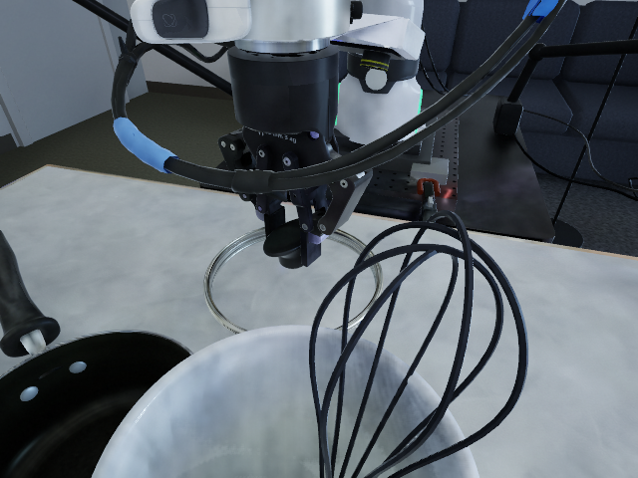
[INFO] the black wire whisk at (430, 250) range from camera (centimeters): 10.4
[INFO] distance camera to pixel (394, 421) (centimeters): 17.0
[INFO] depth to pixel (132, 241) (centimeters): 53.1
[INFO] depth of pixel (199, 359) (centimeters): 15.7
[INFO] camera range to pixel (260, 86) (centimeters): 24.8
[INFO] the black wire whisk at (430, 250) to pixel (166, 393) dist (centimeters): 11.1
[INFO] pixel (28, 218) depth (centimeters): 57.6
